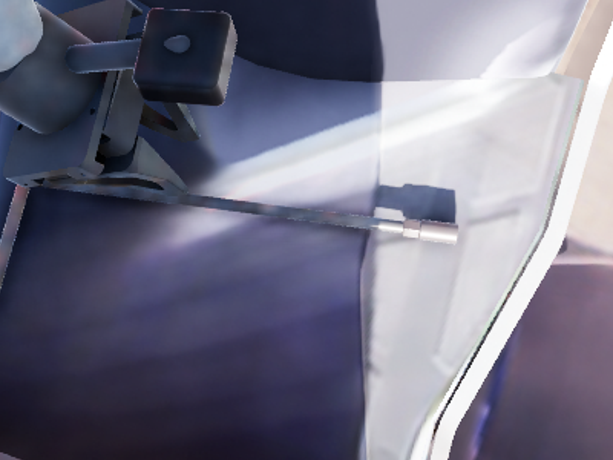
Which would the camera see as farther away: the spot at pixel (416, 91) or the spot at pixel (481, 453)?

spot at pixel (481, 453)

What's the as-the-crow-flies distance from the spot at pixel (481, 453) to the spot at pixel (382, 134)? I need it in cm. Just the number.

41.1

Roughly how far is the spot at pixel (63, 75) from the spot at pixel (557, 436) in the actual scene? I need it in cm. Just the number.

64.2

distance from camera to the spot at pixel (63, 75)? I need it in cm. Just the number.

48.3

